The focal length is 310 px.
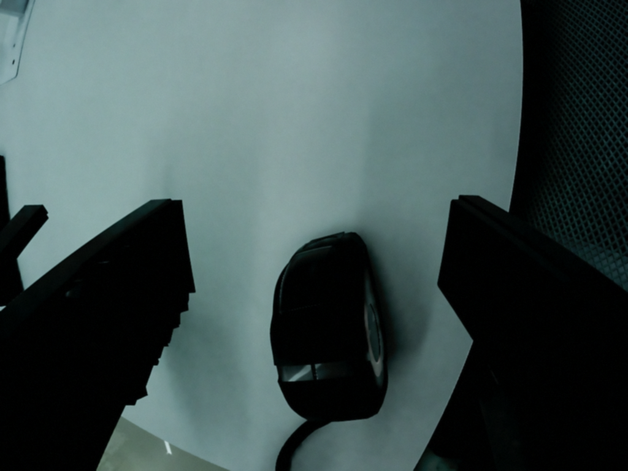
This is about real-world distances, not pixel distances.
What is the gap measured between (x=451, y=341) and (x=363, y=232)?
0.096m

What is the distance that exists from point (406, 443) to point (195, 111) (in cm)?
30.9

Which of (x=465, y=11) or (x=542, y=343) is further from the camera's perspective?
(x=465, y=11)

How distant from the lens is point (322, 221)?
0.192 m

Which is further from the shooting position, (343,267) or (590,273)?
(343,267)

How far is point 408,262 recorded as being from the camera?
7.25 inches

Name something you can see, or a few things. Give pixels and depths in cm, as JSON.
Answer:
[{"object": "black tape measure", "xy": [314, 294], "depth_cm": 12.8}]

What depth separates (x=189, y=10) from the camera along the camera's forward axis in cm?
18.2

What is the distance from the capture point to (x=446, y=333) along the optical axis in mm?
187

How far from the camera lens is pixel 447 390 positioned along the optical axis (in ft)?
0.640

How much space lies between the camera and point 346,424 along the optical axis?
222mm

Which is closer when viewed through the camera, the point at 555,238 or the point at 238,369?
the point at 555,238

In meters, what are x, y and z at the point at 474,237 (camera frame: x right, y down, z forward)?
(0.037, 0.001, 0.065)

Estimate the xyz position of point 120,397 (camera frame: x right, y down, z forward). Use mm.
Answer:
(-36, 30, 44)

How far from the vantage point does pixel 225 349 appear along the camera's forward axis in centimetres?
23.3

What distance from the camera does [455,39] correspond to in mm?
148

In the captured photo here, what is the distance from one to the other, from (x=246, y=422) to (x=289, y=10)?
0.336 meters

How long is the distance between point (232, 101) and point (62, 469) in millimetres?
206
